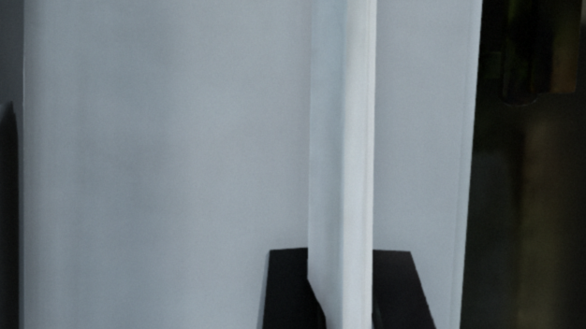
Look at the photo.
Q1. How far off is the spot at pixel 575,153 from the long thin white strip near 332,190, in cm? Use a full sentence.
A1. The segment joining the long thin white strip near 332,190 and the spot at pixel 575,153 has a length of 106.4 cm.

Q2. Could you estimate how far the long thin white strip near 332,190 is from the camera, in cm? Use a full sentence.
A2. The long thin white strip near 332,190 appears at a camera distance of 5.8 cm.

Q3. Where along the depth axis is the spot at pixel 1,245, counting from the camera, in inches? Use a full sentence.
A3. In this image, the depth of the spot at pixel 1,245 is roughly 3.9 in.

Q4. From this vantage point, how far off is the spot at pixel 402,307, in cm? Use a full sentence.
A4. The spot at pixel 402,307 appears at a camera distance of 6.4 cm.

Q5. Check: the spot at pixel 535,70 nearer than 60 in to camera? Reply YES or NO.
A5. YES

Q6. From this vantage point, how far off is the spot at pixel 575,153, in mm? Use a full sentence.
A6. Seen from the camera, the spot at pixel 575,153 lies at a depth of 1007 mm.

